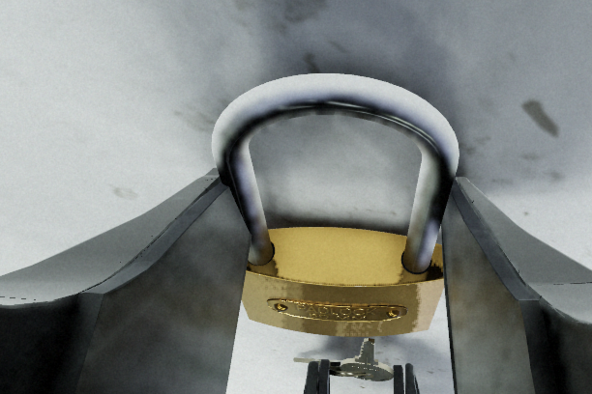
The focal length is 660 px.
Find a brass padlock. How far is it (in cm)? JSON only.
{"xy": [322, 266], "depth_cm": 17.1}
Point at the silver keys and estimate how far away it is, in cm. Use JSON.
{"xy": [365, 363], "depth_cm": 24.0}
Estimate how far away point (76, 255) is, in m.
0.095
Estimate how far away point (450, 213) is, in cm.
13.9
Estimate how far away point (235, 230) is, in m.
0.141
